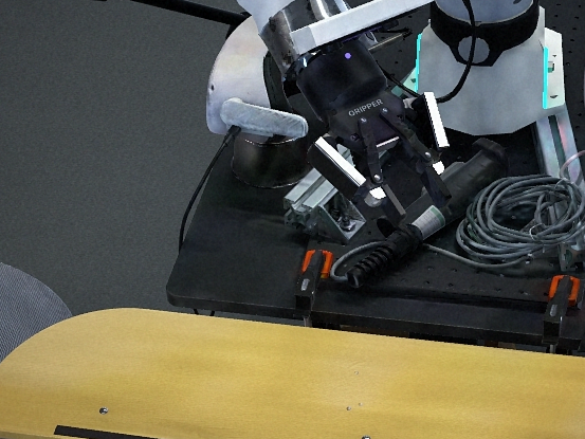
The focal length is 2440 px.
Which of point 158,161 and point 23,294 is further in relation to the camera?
point 158,161

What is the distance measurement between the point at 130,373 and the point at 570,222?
2.096ft

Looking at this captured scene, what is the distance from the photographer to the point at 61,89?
4120mm

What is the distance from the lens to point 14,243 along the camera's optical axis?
12.466 feet

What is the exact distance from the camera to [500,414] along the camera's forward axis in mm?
2040

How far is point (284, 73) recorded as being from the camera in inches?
89.32

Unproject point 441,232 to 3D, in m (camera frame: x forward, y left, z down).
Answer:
(2.650, -0.162, 0.014)

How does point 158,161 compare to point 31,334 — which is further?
point 158,161

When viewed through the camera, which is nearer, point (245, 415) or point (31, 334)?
point (245, 415)

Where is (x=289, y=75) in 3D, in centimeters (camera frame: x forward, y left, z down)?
(228.0, 0.3, -13.5)

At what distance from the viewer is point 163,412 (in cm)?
205.6

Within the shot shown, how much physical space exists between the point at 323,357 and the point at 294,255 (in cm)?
55.1

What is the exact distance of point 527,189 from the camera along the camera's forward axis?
2640 millimetres

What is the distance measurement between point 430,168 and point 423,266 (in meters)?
0.374

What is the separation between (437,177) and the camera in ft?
7.360

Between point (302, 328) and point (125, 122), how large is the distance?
1.944m

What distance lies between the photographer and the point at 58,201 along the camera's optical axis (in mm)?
3879
